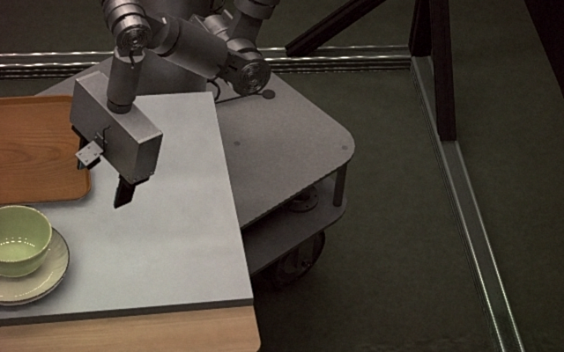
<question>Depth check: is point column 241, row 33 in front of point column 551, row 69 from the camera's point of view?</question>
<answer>yes</answer>
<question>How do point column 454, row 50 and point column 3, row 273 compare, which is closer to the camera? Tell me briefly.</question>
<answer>Point column 3, row 273, it seems.</answer>
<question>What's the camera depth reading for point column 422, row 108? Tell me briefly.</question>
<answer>Looks like 368 cm.</answer>
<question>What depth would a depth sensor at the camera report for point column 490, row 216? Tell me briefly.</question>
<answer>Close to 345 cm.</answer>
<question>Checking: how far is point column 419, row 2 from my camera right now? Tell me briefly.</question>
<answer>Depth: 366 cm.</answer>
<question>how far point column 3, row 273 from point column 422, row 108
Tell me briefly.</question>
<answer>Around 159 cm, point to point.</answer>
